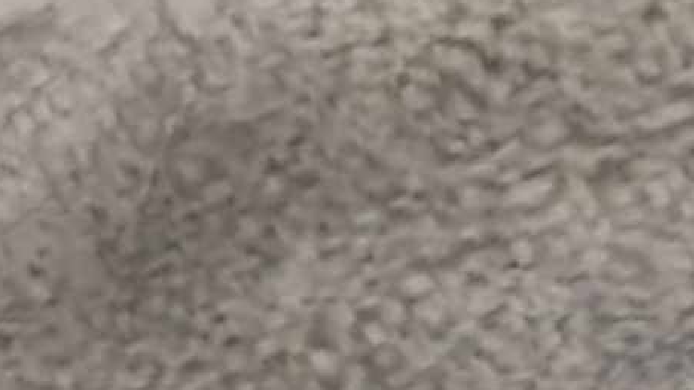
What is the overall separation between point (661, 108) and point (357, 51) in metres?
0.025

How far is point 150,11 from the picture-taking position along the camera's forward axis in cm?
13.8

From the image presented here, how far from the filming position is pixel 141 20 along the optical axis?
5.45 inches

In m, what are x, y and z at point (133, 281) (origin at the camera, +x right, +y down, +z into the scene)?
(-0.018, 0.007, 0.140)

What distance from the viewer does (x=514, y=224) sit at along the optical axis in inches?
5.27

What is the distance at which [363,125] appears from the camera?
13.5 centimetres

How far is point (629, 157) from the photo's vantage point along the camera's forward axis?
0.431 feet

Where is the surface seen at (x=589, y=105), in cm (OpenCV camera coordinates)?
(2.0, -0.7, 13.1)

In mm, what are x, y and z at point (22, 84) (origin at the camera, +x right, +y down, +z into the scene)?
(-28, -9, 140)

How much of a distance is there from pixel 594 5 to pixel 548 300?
0.082 feet

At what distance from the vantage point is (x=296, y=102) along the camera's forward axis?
13.7 cm

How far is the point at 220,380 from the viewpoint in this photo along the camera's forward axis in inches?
5.54

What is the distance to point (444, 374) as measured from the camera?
0.462 feet

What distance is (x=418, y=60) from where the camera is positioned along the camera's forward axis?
13.5cm
